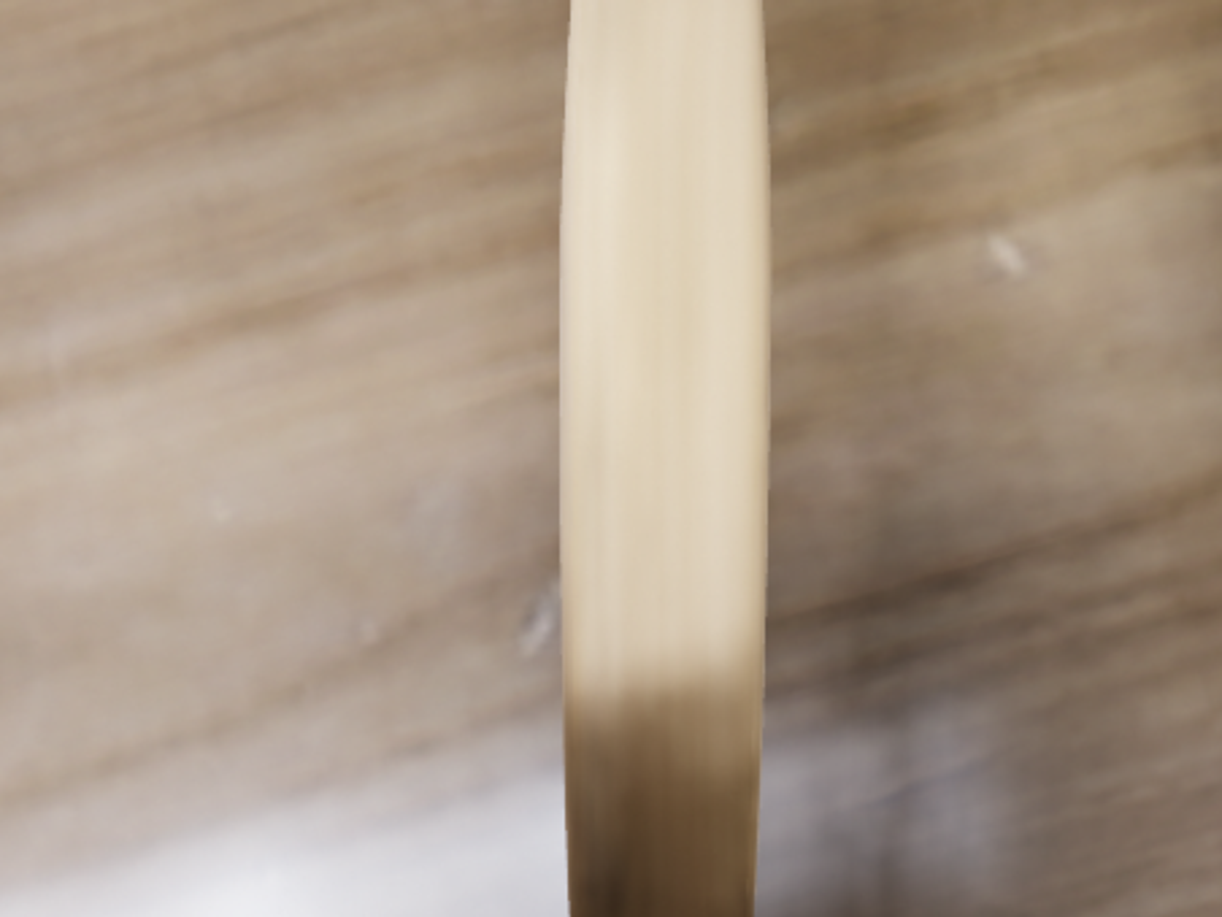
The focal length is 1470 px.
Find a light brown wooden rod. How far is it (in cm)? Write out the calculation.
Position in the image: (625, 631)
Edge pixels: (559, 519), (767, 519)
Size in pixels = 767 - 559 = 208 px
True size ≈ 1.4 cm
Distance = focal length * true size / size in pixels = 1470 * 1.4 / 208 = 9.9 cm
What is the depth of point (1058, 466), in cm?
16.7
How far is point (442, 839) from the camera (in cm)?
16.8
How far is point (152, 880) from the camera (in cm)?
16.8
